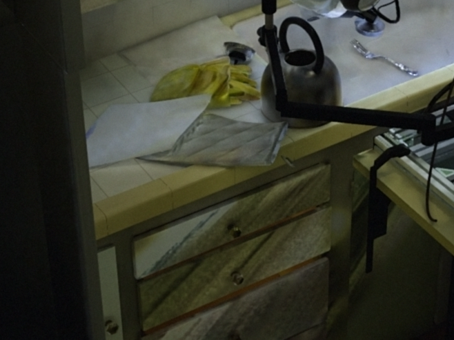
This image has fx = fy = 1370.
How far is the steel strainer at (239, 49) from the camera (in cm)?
352.3
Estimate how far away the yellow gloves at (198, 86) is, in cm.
326.6
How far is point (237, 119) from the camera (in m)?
3.149
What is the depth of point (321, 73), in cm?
307.8
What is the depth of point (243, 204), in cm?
306.8
